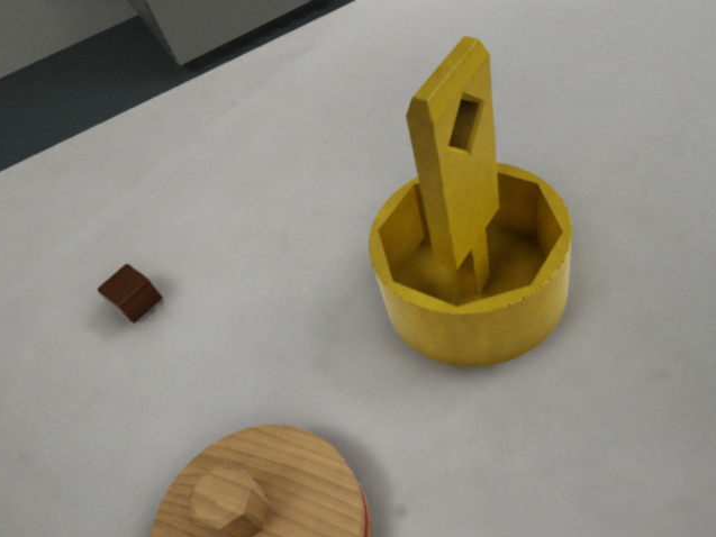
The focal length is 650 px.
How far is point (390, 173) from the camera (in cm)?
28.0
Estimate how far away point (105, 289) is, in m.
0.250
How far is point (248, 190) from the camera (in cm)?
29.0
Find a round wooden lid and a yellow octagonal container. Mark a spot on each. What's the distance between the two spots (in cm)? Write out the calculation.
Round wooden lid: at (254, 491), depth ~ 16.6 cm
Yellow octagonal container: at (497, 292), depth ~ 23.0 cm
Gap in the image plane ~ 9.0 cm
Depth gap = 23.0 - 16.6 = 6.4 cm
Total distance = sqrt(gap in the image plane**2 + depth gap**2) = sqrt(9.0**2 + 6.4**2) = 11.0 cm
